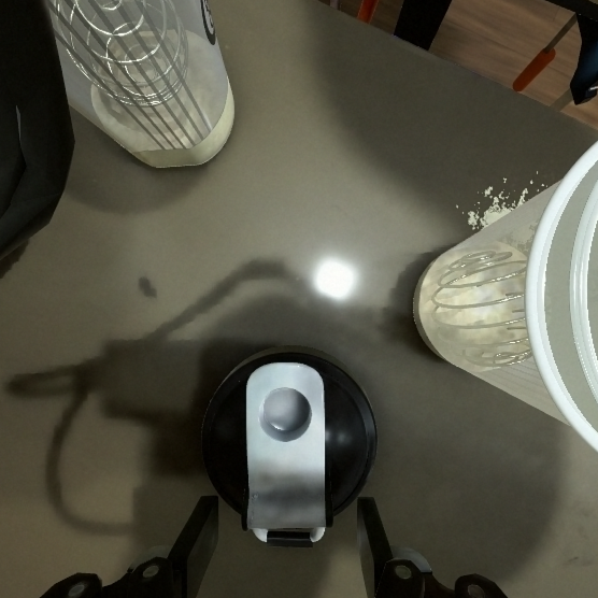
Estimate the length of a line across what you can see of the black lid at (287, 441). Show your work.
Actual span ≈ 9.3 cm
Endpoints: (232, 508), (348, 368)
Apparent span = √((348 − 232)² + (508 − 368)²) = 182 px
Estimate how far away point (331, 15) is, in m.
0.18
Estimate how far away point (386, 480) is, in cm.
18.5
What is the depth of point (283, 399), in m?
0.14
